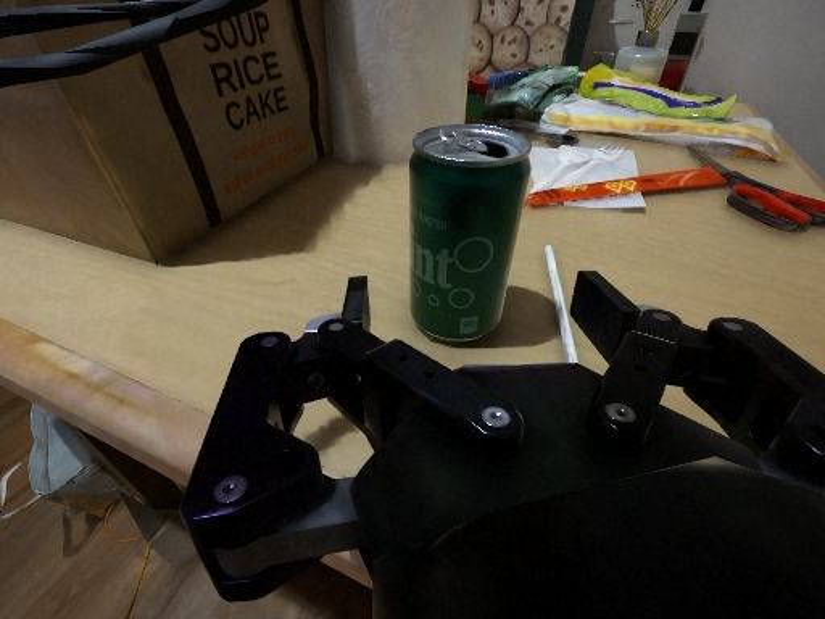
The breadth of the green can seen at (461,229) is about five centimetres.
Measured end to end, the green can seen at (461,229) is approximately eleven centimetres.
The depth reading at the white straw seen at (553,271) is twenty-seven centimetres.
